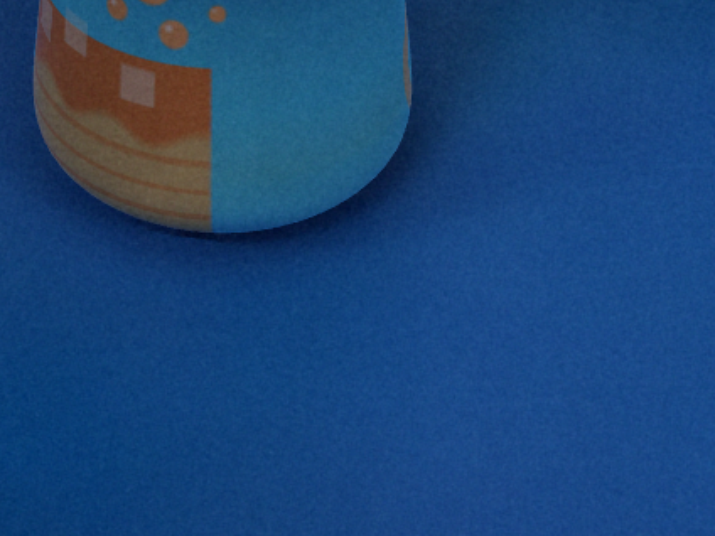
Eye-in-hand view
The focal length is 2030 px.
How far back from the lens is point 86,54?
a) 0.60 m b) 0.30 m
b
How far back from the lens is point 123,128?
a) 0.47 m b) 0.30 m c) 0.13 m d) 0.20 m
b
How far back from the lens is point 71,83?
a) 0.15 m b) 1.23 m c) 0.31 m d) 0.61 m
c
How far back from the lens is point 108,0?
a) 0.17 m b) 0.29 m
b
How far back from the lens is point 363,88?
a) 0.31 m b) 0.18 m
a
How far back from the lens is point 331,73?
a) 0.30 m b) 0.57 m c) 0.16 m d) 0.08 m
a
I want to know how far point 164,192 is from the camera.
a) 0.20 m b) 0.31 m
b
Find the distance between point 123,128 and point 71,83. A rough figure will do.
0.01 m
